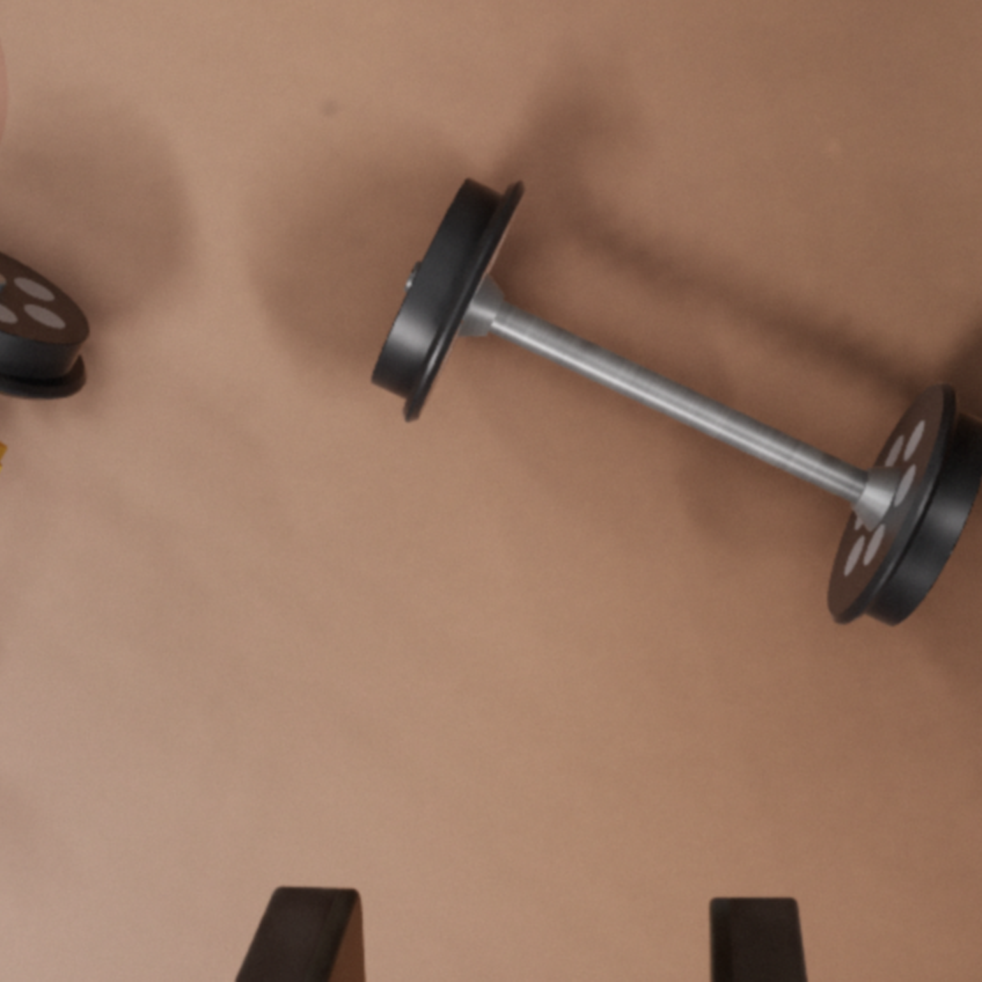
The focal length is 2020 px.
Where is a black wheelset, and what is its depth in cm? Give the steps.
Position in the image: (447, 289)
Edge pixels: (410, 275), (960, 533)
Size in pixels = √((960 - 410)² + (533 - 275)²) = 608 px
Real size ≈ 11.7 cm
Depth = focal length · real size / size in pixels = 2020 · 11.7 / 608 = 38.9 cm
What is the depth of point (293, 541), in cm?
44.9
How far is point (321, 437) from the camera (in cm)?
44.4
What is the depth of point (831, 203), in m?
0.43
